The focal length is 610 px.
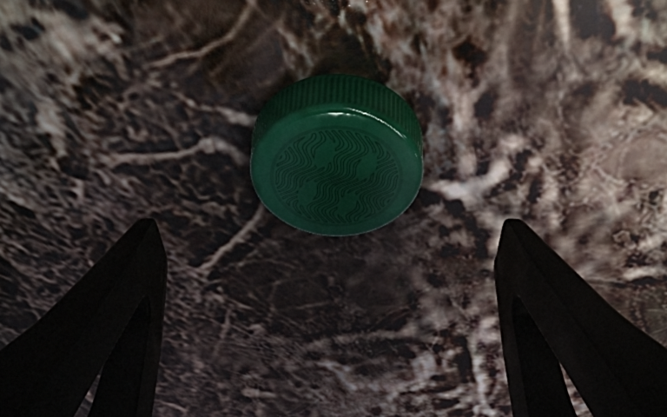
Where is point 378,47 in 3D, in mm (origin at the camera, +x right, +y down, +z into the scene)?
(9, -34, 127)

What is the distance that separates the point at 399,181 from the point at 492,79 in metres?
0.030

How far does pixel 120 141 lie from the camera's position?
146 millimetres

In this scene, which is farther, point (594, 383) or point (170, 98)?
point (170, 98)

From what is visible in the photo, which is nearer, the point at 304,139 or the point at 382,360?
the point at 304,139

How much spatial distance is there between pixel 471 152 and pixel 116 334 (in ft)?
0.296

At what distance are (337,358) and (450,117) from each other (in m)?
0.104

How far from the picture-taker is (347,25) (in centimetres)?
12.4

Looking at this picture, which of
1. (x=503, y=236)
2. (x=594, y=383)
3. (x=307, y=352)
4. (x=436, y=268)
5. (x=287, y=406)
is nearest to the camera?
(x=594, y=383)

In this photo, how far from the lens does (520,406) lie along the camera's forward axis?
0.110 metres

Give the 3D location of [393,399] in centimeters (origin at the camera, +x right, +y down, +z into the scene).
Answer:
(2.3, 7.1, 22.9)

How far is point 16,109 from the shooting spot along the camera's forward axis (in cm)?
14.0

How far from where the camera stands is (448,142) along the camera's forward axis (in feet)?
0.473

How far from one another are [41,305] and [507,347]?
14.6 cm

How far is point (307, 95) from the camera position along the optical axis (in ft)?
0.424

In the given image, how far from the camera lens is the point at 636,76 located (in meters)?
0.131

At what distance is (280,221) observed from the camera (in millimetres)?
164
